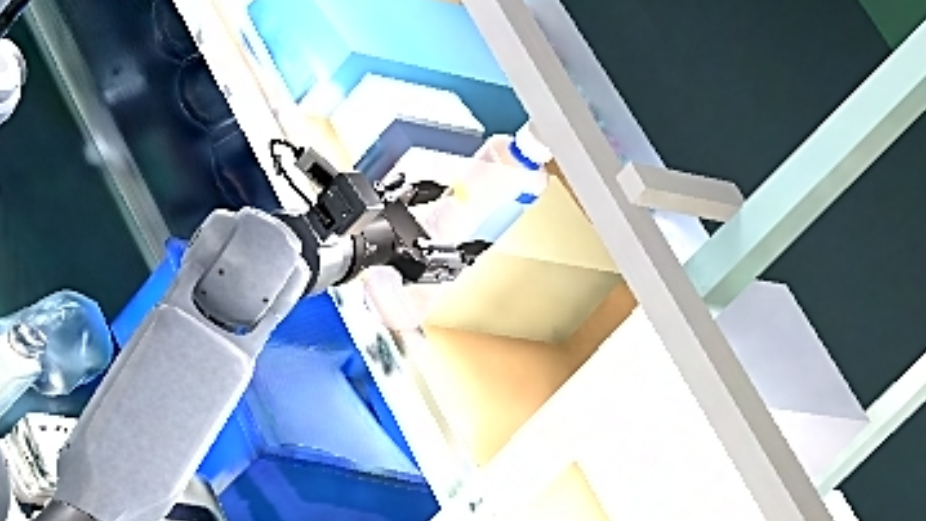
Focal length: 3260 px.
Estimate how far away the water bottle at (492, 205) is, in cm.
287.4
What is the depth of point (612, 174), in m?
2.70
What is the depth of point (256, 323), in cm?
265.3
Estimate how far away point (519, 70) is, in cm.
276.1
